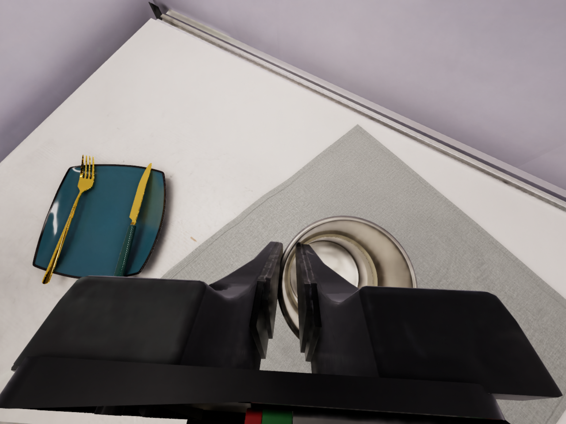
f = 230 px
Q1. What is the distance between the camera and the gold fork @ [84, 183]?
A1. 39.4 centimetres

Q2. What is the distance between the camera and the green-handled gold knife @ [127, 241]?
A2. 34.9 centimetres

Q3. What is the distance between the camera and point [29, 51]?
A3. 42.2 centimetres

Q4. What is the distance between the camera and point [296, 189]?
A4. 40.1 centimetres

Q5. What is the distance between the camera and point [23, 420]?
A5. 31.3 centimetres

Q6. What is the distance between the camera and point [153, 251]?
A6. 37.6 centimetres

